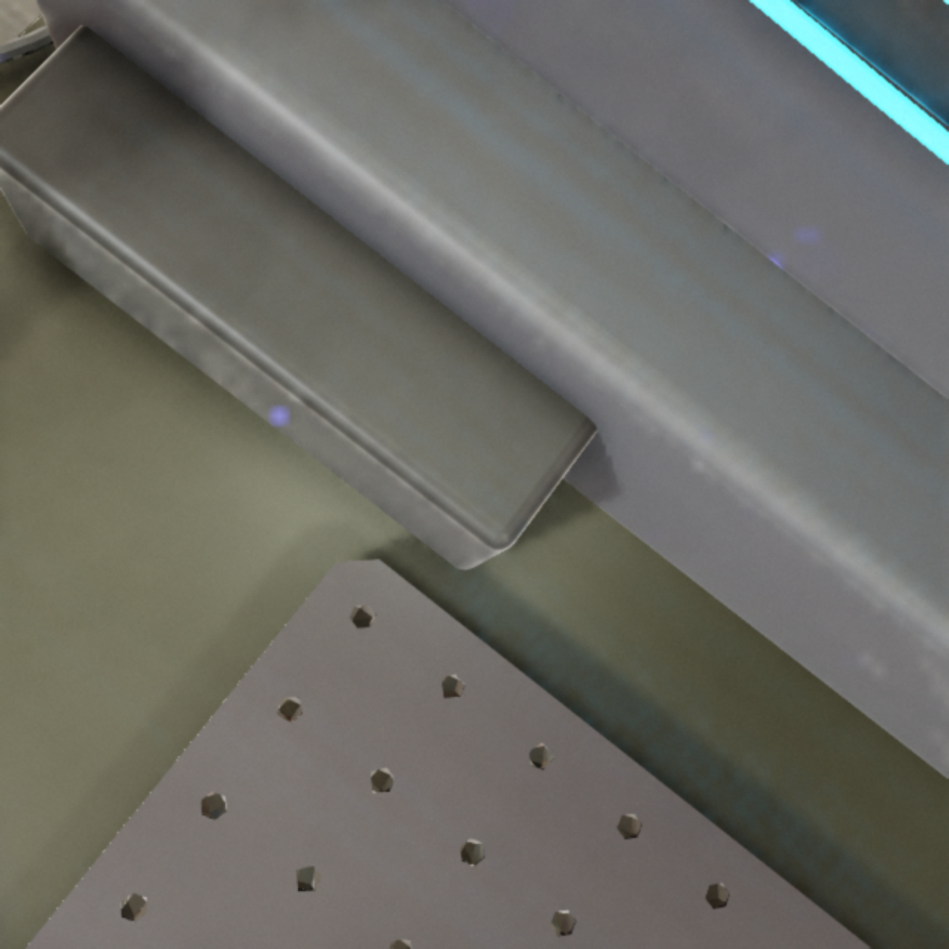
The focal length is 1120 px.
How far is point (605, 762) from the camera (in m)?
0.25
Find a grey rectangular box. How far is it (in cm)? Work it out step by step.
Position in the image: (375, 380)
Opposite edges: (11, 95), (541, 508)
Span in pixels = sqrt((541 - 11)^2 + (508 - 95)^2) = 672 px
Physical span: about 12.8 cm
Depth = focal length * physical span / span in pixels = 1120 * 12.8 / 672 = 21.3 cm
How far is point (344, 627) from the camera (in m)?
0.25
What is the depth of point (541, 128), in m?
0.20
